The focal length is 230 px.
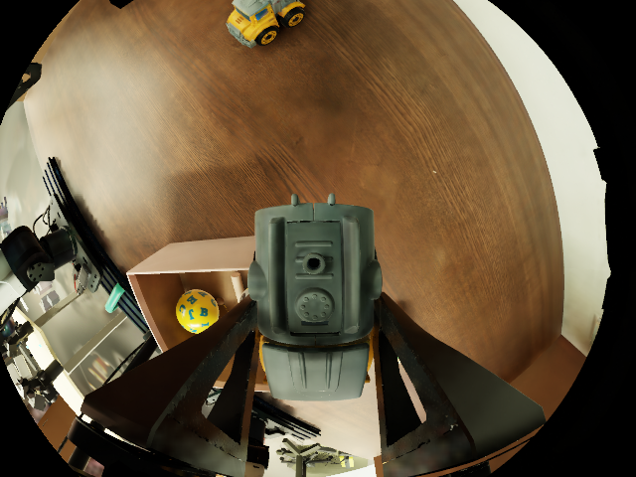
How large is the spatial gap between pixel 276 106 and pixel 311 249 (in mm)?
243

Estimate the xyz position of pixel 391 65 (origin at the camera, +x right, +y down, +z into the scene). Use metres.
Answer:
(0.094, -0.223, 0.231)

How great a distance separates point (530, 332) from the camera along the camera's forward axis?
15.27 inches

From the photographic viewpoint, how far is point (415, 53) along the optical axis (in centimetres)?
22.3

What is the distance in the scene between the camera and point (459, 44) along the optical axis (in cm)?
21.2

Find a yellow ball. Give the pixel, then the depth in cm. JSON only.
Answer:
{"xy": [194, 314], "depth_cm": 26.5}

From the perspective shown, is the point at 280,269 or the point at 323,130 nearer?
the point at 280,269

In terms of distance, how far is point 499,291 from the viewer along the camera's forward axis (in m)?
0.338

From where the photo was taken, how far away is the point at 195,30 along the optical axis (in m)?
0.202

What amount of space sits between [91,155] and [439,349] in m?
0.498

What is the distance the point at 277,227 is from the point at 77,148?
0.492 meters

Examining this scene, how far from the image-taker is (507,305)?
0.351 m

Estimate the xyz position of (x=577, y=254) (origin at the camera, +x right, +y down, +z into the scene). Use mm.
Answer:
(559, 35, 271)

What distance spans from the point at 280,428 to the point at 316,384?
1.578ft

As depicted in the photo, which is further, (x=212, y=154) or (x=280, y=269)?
(x=212, y=154)

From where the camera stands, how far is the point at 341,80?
239 mm

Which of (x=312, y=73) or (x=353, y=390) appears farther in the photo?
(x=312, y=73)

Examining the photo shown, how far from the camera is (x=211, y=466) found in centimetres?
3.5
